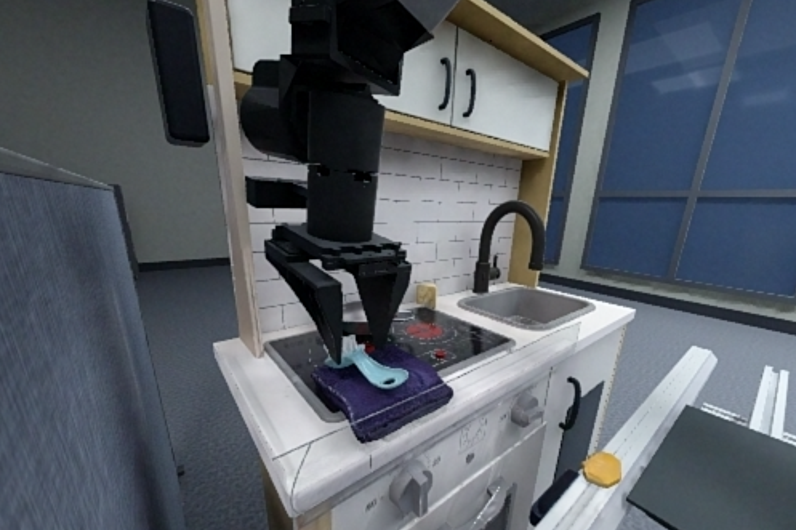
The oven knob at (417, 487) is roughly 32 millimetres across.
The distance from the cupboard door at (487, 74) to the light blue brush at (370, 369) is 497 millimetres.
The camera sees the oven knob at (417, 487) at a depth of 263 millimetres.
